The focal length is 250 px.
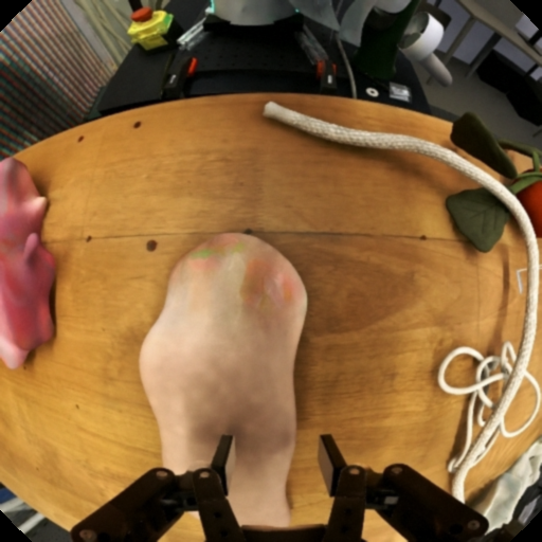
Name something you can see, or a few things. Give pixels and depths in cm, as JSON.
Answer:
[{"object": "emergency stop button", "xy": [150, 32], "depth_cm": 27.6}, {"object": "white rope", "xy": [488, 182], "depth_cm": 14.0}, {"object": "thin white cord", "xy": [483, 363], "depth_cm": 15.5}]

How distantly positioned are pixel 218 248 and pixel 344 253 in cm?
9.3

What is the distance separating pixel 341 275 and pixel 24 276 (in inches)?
10.47

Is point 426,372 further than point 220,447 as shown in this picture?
Yes

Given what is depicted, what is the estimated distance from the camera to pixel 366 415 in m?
0.166

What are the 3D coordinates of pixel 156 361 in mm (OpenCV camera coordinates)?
(-71, 56, 135)

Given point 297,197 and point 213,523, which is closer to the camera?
point 213,523

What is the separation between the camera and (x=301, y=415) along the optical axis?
167mm

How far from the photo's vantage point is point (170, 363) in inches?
5.28

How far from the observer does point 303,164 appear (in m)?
0.187

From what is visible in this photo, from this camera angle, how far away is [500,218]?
5.88 inches

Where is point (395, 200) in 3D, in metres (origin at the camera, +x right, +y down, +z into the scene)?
(0.104, -0.059, 0.184)

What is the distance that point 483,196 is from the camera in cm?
16.1

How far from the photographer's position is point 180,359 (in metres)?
0.135

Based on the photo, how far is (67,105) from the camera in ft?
2.332

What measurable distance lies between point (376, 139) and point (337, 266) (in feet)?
0.354

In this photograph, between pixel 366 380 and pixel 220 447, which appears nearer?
pixel 220 447

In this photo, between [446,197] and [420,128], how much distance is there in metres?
0.078
